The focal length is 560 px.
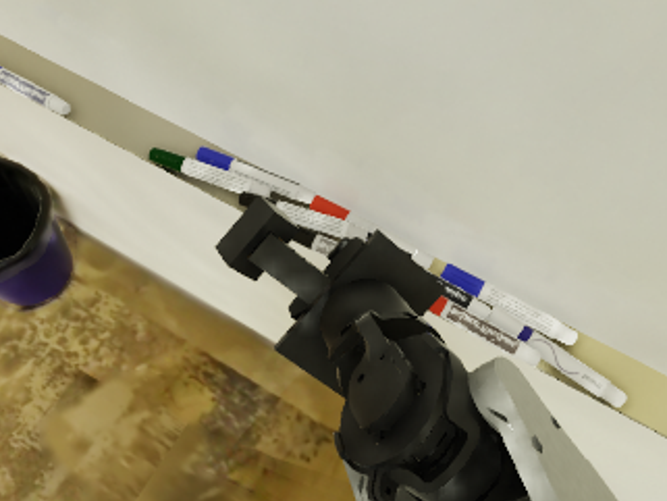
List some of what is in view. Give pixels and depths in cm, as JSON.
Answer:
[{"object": "red-capped marker", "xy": [508, 348], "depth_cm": 51.3}]

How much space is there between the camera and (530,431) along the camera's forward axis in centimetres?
21.7

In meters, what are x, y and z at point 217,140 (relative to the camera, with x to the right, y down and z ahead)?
(-0.129, -0.123, 0.615)

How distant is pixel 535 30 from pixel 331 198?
30.6cm

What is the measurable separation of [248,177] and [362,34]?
0.249m

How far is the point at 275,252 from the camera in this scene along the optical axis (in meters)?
0.322

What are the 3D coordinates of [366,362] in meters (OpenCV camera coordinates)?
(0.015, 0.051, 0.257)

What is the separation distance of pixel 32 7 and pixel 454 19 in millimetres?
485

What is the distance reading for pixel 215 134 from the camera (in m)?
0.606

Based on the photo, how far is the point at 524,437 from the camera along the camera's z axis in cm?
21.4

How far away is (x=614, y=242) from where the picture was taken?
0.416 meters

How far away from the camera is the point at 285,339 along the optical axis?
0.358m

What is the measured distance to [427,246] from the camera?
1.847ft

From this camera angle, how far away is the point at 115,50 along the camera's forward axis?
57.4 cm
